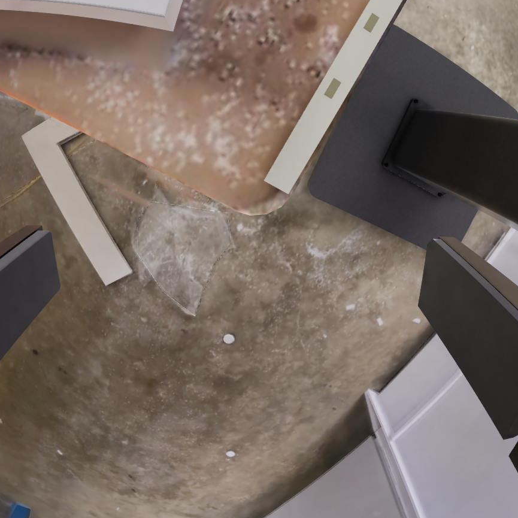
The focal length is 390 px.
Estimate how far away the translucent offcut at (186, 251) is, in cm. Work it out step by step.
True span ≈ 23.1 cm
Endpoints: (137, 226), (214, 266)
Span in pixels = √((214 − 137)² + (266 − 226)²) = 87 px
Depth = focal length × true span / span in pixels = 390 × 23.1 / 87 = 103.6 cm
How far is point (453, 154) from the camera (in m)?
0.648
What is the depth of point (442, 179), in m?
0.663
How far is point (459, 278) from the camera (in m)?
0.063
